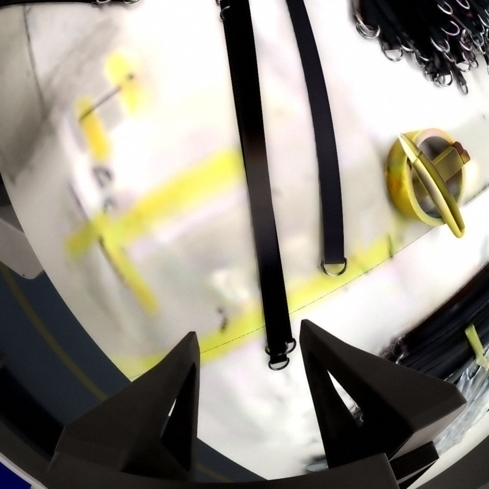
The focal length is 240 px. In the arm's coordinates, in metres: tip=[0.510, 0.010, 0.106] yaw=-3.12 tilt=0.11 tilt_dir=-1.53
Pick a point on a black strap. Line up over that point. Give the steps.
Black strap: at (256, 132)
Where the gripper would land: (240, 262)
Error right in the picture ≈ 0.018 m
Error up in the picture ≈ 0.107 m
Picture right, in the arm's axes = (cos(yaw), sin(yaw)) = (cos(-3.12), sin(-3.12)) = (-1.000, -0.022)
Picture up, in the arm's axes = (-sin(yaw), cos(yaw)) = (0.022, -1.000)
Move = error right × picture right + error up × picture up = 0.018 × (-1.000, -0.022) + 0.107 × (0.022, -1.000) = (-0.016, -0.107) m
Target = tip + move = (0.510, 0.010) + (-0.016, -0.107) = (0.494, -0.097) m
Distance to move = √((-0.016)² + (-0.107)²) = 0.108 m
Lined up before the move (within 0.02 m)? 0.108 ≥ 0.02, so no
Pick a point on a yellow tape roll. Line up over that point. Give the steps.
Yellow tape roll: at (397, 194)
Where the gripper would land: (240, 262)
Error right in the picture ≈ 0.143 m
Error up in the picture ≈ 0.056 m
Picture right, in the arm's axes = (cos(yaw), sin(yaw)) = (cos(-3.12), sin(-3.12)) = (-1.000, -0.022)
Picture up, in the arm's axes = (-sin(yaw), cos(yaw)) = (0.022, -1.000)
Move = error right × picture right + error up × picture up = 0.143 × (-1.000, -0.022) + 0.056 × (0.022, -1.000) = (-0.142, -0.059) m
Target = tip + move = (0.510, 0.010) + (-0.142, -0.059) = (0.368, -0.049) m
Distance to move = √((-0.142)² + (-0.059)²) = 0.154 m
Lined up before the move (within 0.02 m)? 0.154 ≥ 0.02, so no
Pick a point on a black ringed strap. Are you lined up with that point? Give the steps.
Black ringed strap: at (334, 213)
Where the gripper would land: (240, 262)
Error right in the picture ≈ 0.081 m
Error up in the picture ≈ 0.040 m
Picture right, in the arm's axes = (cos(yaw), sin(yaw)) = (cos(-3.12), sin(-3.12)) = (-1.000, -0.022)
Picture up, in the arm's axes = (-sin(yaw), cos(yaw)) = (0.022, -1.000)
Move = error right × picture right + error up × picture up = 0.081 × (-1.000, -0.022) + 0.040 × (0.022, -1.000) = (-0.080, -0.042) m
Target = tip + move = (0.510, 0.010) + (-0.080, -0.042) = (0.430, -0.032) m
Distance to move = √((-0.080)² + (-0.042)²) = 0.090 m
Lined up (within 0.02 m)? 0.090 ≥ 0.02, so no
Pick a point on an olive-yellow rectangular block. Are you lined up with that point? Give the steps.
Olive-yellow rectangular block: at (446, 164)
Where the gripper would land: (240, 262)
Error right in the picture ≈ 0.195 m
Error up in the picture ≈ 0.087 m
Picture right, in the arm's axes = (cos(yaw), sin(yaw)) = (cos(-3.12), sin(-3.12)) = (-1.000, -0.022)
Picture up, in the arm's axes = (-sin(yaw), cos(yaw)) = (0.022, -1.000)
Move = error right × picture right + error up × picture up = 0.195 × (-1.000, -0.022) + 0.087 × (0.022, -1.000) = (-0.193, -0.091) m
Target = tip + move = (0.510, 0.010) + (-0.193, -0.091) = (0.317, -0.081) m
Distance to move = √((-0.193)² + (-0.091)²) = 0.213 m
Lined up (within 0.02 m)? 0.213 ≥ 0.02, so no
